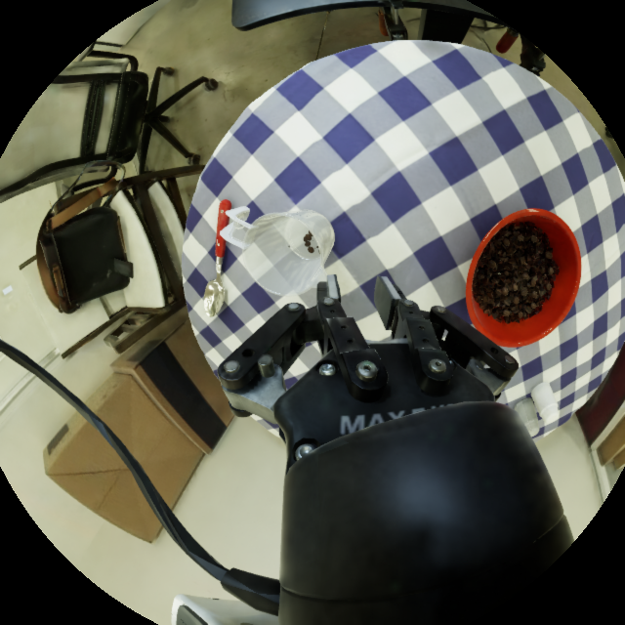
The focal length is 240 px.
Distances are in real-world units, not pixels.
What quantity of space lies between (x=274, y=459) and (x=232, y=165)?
101.6 centimetres

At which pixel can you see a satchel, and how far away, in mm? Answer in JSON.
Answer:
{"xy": [82, 273], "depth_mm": 591}

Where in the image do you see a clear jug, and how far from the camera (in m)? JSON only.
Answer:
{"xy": [268, 257], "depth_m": 0.264}

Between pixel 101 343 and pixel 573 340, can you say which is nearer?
pixel 573 340

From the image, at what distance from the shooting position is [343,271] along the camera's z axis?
0.982ft

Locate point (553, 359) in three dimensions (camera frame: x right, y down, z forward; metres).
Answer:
(0.406, 0.080, 0.252)

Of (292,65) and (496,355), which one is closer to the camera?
(496,355)

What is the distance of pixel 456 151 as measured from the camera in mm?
183

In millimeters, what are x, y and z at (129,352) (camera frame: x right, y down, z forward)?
(-847, 183, 875)

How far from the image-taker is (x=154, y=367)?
2.548ft

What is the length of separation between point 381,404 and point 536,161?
1.043ft

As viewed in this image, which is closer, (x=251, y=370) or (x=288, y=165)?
(x=251, y=370)

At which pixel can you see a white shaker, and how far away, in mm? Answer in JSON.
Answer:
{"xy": [544, 393], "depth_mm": 261}

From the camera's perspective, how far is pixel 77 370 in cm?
71.4

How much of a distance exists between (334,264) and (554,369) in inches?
16.92

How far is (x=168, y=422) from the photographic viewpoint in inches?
32.43

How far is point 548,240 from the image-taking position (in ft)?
0.561

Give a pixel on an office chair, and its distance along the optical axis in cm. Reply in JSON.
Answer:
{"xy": [115, 126], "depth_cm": 46.0}

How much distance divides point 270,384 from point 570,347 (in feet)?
1.546

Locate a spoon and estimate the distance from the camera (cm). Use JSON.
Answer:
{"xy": [213, 296], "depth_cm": 37.8}

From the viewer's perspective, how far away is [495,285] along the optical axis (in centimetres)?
22.3

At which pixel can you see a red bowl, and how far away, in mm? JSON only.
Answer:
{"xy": [570, 253], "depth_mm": 147}

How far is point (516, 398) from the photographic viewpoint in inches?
12.31
